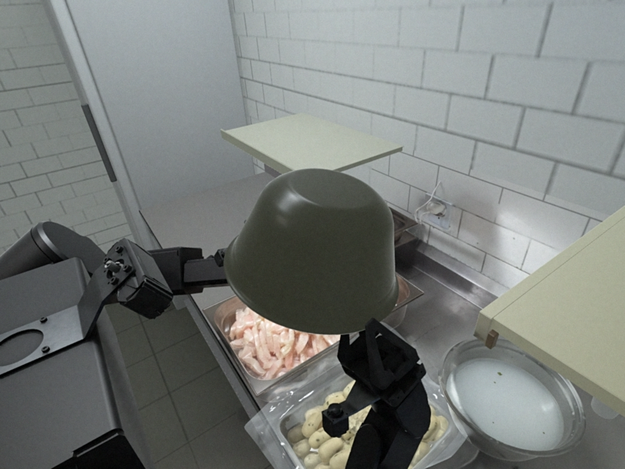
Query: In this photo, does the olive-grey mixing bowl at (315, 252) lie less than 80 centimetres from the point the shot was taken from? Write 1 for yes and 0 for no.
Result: 1
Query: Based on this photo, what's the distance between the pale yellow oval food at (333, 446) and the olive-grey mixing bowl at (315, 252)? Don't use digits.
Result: Fifty centimetres.
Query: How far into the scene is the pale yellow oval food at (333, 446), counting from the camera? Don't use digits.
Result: Seventy-one centimetres.
